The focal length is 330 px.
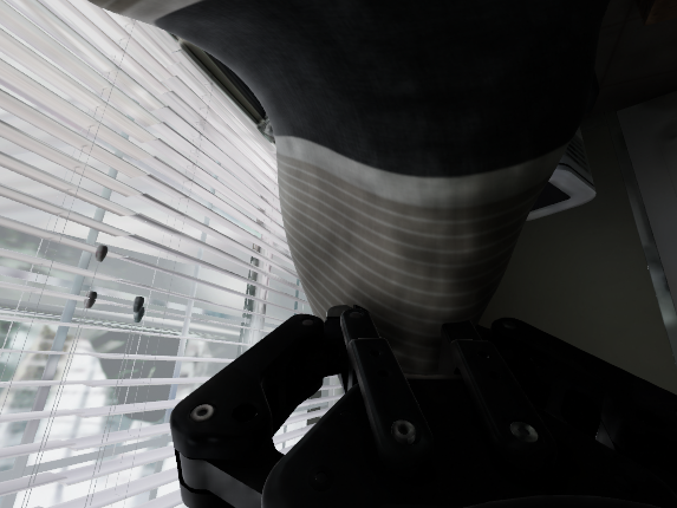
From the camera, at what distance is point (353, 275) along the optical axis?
13.8cm

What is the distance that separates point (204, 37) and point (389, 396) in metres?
0.141

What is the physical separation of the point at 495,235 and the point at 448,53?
62 mm

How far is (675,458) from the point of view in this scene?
0.077 metres

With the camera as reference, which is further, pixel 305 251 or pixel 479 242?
pixel 305 251

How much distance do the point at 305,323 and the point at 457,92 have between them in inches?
3.58

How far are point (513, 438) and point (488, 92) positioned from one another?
0.311 feet

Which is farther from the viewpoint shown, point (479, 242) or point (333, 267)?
point (333, 267)

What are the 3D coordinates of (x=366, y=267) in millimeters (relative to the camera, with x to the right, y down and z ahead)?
(11, 5, 132)

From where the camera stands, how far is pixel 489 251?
11.9cm

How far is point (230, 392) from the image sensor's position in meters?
0.084

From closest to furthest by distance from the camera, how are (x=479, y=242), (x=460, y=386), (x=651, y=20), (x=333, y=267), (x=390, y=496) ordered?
(x=390, y=496)
(x=460, y=386)
(x=479, y=242)
(x=333, y=267)
(x=651, y=20)

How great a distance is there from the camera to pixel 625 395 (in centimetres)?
8.8

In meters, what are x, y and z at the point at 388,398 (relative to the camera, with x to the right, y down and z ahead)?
(0.012, 0.034, 0.078)

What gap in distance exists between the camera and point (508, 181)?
4.40 inches

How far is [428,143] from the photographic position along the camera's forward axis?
10.2 cm

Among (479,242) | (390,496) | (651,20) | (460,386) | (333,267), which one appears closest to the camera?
(390,496)

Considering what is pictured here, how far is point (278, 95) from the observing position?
132 mm

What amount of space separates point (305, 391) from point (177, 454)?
0.045 m

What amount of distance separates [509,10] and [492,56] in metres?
0.015

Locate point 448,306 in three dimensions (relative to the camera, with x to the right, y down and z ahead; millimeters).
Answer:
(40, 19, 119)

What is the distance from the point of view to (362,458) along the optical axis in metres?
0.070

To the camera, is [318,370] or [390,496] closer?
[390,496]
